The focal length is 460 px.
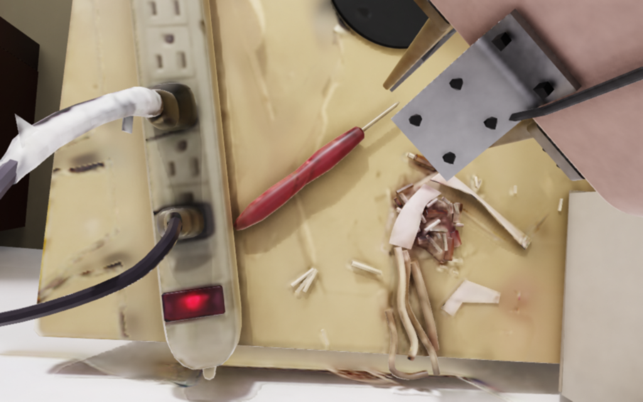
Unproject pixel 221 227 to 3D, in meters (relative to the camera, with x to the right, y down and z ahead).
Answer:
(-0.059, 0.016, 0.272)

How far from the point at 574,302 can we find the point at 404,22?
0.785 feet

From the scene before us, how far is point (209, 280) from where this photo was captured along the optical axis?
10.62 inches

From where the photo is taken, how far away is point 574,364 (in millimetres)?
333

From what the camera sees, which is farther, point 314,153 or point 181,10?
point 314,153

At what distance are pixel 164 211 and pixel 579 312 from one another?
29.5 cm

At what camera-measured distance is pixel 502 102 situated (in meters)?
0.14

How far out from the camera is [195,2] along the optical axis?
0.893 feet

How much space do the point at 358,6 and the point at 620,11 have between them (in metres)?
0.25

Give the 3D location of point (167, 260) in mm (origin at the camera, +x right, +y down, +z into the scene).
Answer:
(-90, 35, 266)

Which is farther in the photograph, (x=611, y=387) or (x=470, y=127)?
(x=611, y=387)

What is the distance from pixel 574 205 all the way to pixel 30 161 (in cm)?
34.6

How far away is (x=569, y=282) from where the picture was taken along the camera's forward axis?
34.4 cm

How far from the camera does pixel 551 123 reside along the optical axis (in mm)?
144

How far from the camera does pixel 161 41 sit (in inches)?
10.55

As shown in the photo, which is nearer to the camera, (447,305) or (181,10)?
(181,10)

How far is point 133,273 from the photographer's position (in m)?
0.19
